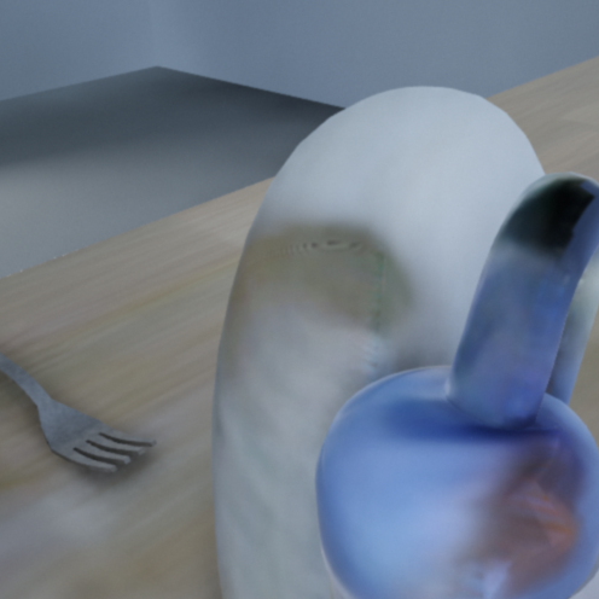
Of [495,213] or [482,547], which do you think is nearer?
[482,547]

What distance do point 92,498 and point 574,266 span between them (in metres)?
0.235

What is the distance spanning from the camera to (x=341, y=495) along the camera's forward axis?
0.130 metres

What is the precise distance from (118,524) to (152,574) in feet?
0.096

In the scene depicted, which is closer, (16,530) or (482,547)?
(482,547)

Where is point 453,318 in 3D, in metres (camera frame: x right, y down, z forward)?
(0.036, 0.004, 0.178)

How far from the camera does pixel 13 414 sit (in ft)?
1.152

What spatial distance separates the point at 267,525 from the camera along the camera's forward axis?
19.5 cm

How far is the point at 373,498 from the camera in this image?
4.98 inches

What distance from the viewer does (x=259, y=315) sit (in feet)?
0.604

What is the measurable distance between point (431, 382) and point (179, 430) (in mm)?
208

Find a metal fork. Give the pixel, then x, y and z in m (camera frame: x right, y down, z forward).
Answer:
(56, 426), at (-0.107, 0.056, 0.336)

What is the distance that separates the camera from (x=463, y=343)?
0.138m

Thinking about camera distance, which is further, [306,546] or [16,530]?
[16,530]

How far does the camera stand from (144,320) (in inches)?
16.53

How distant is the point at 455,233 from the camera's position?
0.177 metres

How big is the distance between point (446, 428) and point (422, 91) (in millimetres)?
107

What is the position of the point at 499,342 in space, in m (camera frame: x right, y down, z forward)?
(0.034, 0.007, 0.129)
